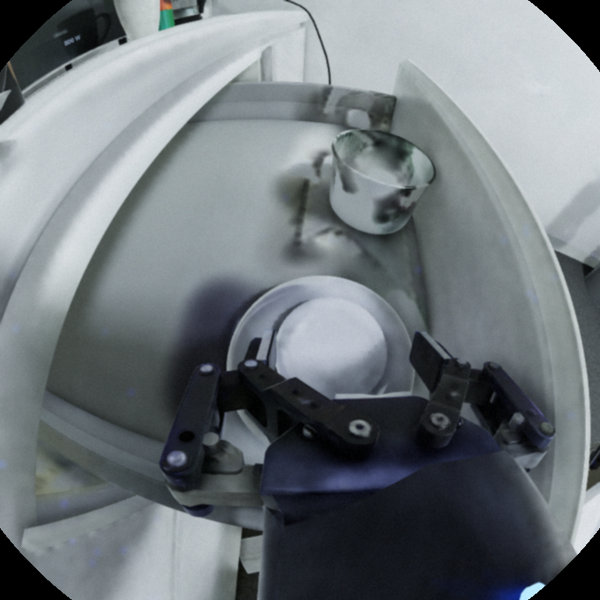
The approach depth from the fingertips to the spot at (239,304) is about 2.4in.
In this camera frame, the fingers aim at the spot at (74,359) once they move down.
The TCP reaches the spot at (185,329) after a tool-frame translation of 5.1in to the left, 0.6in down and 1.7in forward.
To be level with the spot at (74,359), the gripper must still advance 0.4in.
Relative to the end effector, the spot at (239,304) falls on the left.
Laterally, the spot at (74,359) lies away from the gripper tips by 10.3in to the left.
